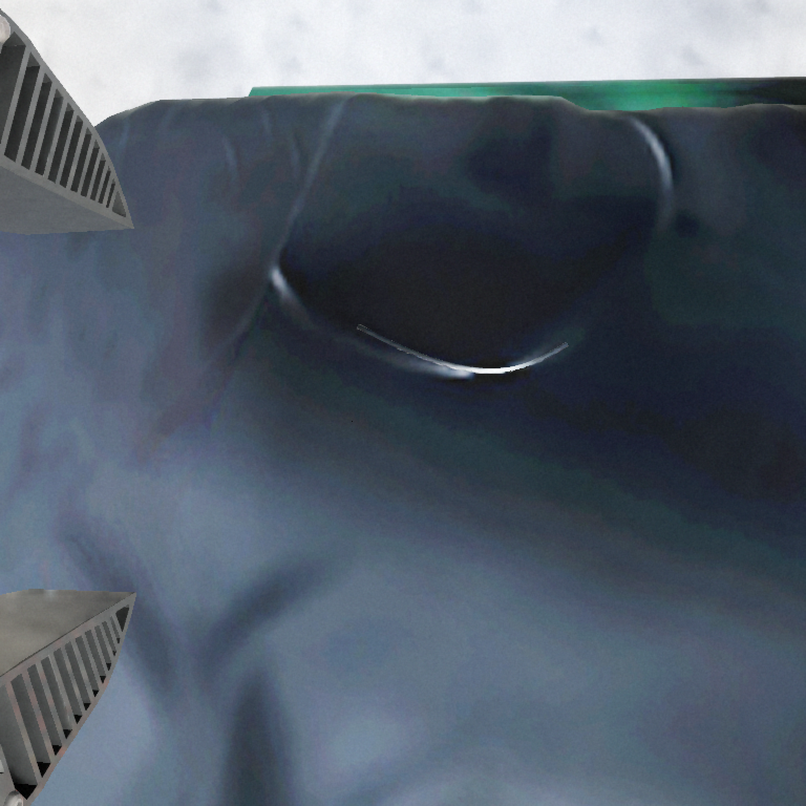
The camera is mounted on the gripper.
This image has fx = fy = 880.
point 176,104 height off gripper centerline, wrist view = 8.7 centimeters up
remaining stroke from the gripper tips to point 566,738 = 2.9 centimeters
point 566,738 in-plane end effector correction = 9.6 centimeters right / 7.4 centimeters down
jaw tip to point 106,379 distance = 5.2 centimeters
